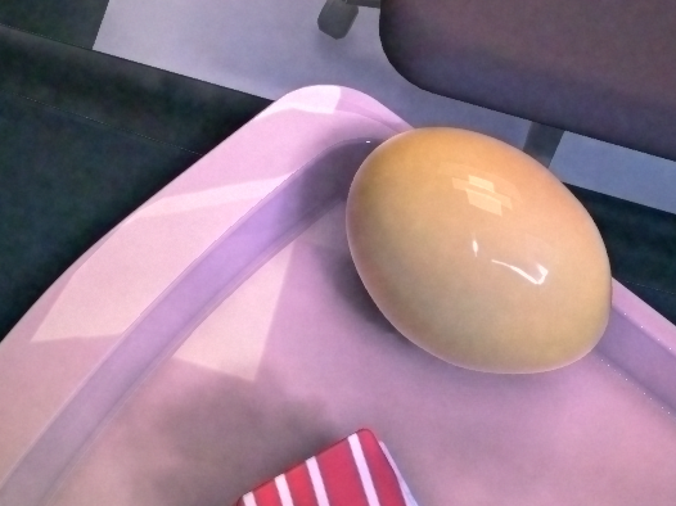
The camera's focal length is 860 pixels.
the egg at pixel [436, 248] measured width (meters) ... 0.055
